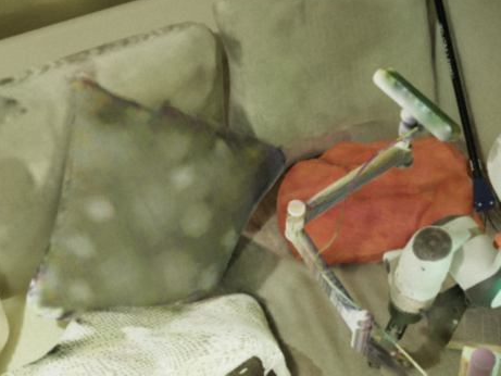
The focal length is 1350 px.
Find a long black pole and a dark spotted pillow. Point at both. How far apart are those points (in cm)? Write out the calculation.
Long black pole: pixel (479, 203), depth ≈ 290.9 cm
Dark spotted pillow: pixel (143, 179), depth ≈ 270.2 cm
Difference across the image ≈ 71.4 cm
Depth difference = 290.9 − 270.2 = 20.7 cm
Distance = √(difference across the image² + depth difference²) = √(71.4² + 20.7²) = 74.3 cm
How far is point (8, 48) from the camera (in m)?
2.906
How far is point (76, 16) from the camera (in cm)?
314.0
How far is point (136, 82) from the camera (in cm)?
270.7
